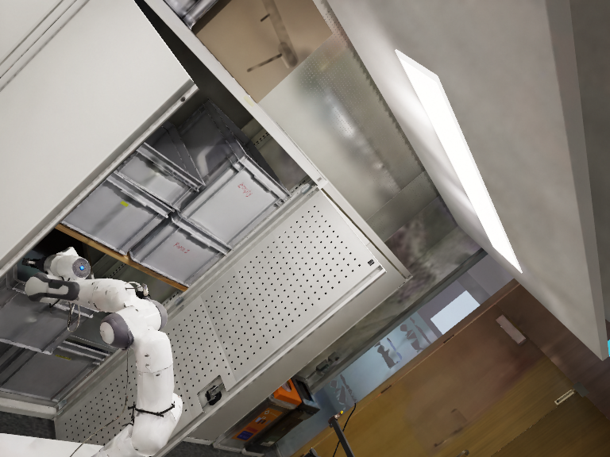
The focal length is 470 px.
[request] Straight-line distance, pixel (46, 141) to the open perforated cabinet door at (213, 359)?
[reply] ~1.27 m.
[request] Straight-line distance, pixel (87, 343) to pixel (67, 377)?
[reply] ~0.27 m.
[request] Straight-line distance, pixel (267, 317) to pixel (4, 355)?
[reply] ~1.29 m.
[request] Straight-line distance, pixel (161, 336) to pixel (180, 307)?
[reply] ~1.01 m.
